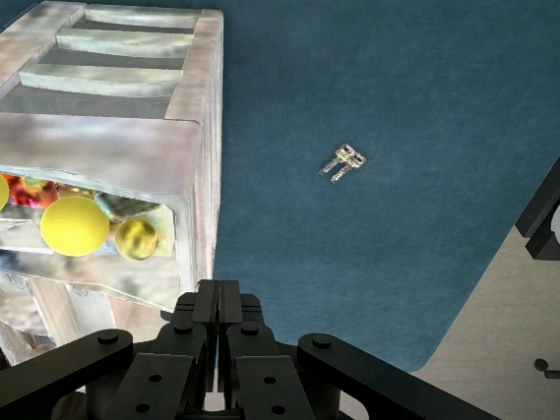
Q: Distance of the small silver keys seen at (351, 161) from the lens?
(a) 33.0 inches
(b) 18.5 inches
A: b
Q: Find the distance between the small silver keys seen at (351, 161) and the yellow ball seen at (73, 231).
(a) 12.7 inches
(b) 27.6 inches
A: a
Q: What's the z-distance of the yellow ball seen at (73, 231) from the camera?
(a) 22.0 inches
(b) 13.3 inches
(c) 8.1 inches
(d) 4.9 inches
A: c
